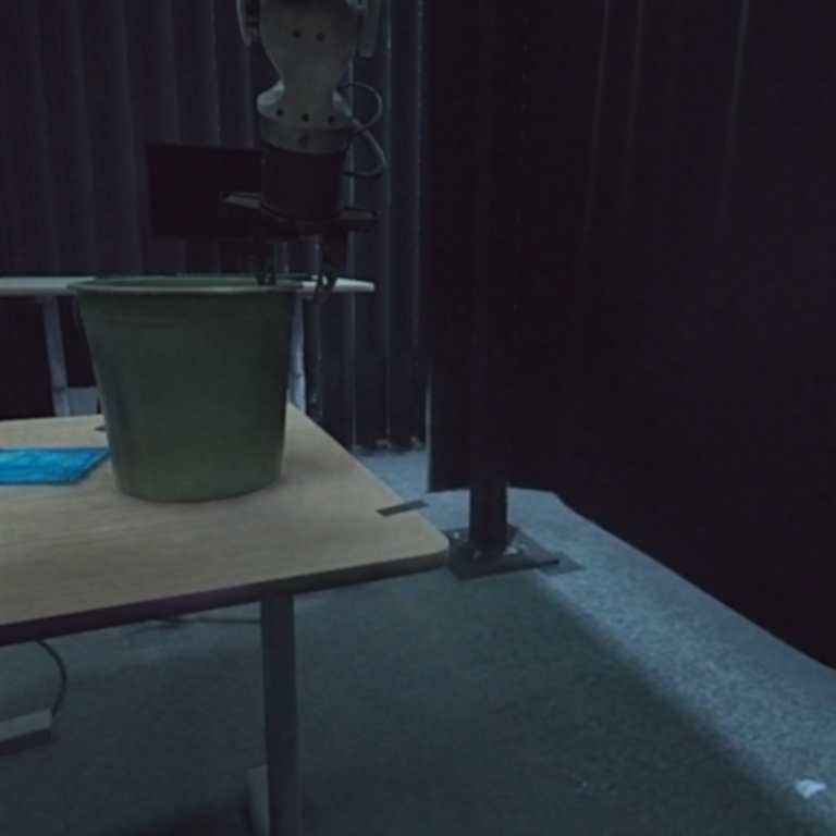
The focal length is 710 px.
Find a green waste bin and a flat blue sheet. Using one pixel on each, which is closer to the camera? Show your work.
Green waste bin: pixel (164, 414), depth ≈ 63.2 cm
Flat blue sheet: pixel (48, 469), depth ≈ 74.1 cm
Comparison: 63.2 < 74.1
Answer: green waste bin
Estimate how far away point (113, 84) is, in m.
2.268
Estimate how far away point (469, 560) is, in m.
1.926
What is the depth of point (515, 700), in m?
1.355
